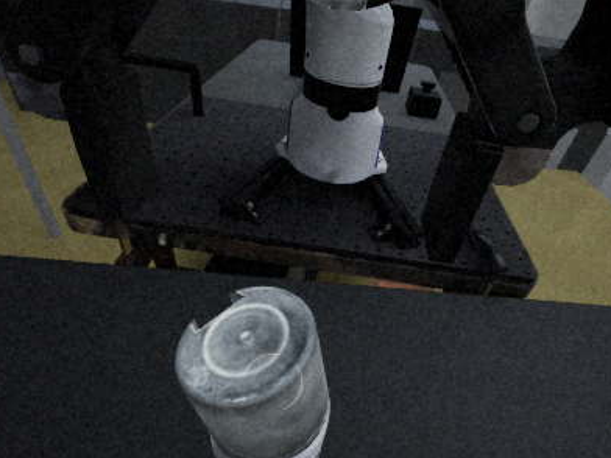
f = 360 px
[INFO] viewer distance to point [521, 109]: 68 millimeters
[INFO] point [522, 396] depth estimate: 363 millimeters
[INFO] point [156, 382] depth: 355 millimeters
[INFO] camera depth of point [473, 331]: 423 millimeters
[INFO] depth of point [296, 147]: 538 millimeters
